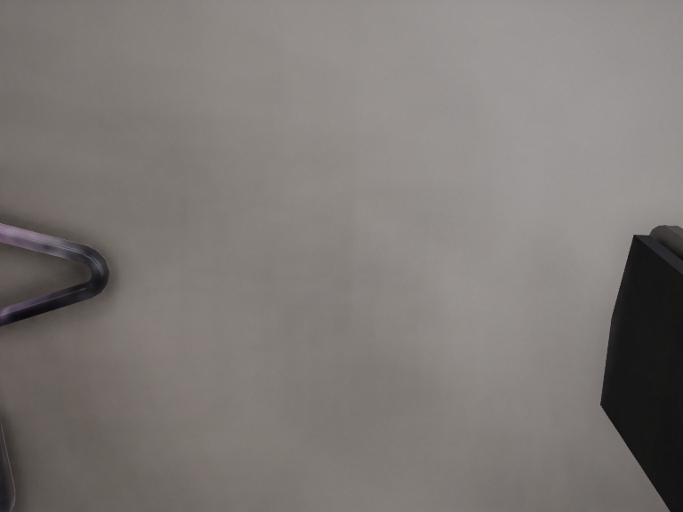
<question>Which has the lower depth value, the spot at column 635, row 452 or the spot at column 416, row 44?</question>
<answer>Pretty sure it's the spot at column 635, row 452.</answer>
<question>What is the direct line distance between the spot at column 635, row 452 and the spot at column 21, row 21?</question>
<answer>I get 106 mm.</answer>
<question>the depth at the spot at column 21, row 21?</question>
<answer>The depth is 113 mm.</answer>
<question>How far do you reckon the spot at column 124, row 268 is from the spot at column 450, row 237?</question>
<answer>That's roughly 57 mm.</answer>
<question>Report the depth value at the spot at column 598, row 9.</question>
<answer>Estimated at 115 mm.</answer>
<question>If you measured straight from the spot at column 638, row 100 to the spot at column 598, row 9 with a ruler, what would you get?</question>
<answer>Close to 16 mm.</answer>
